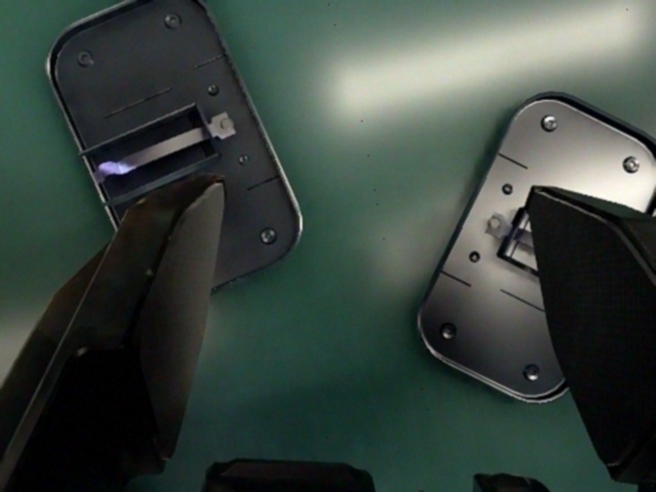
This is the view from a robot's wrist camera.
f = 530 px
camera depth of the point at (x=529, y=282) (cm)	12.5
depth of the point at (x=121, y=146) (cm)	12.2
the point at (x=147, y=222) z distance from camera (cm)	7.3
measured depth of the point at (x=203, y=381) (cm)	12.4
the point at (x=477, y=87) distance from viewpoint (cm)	12.7
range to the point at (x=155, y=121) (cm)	11.8
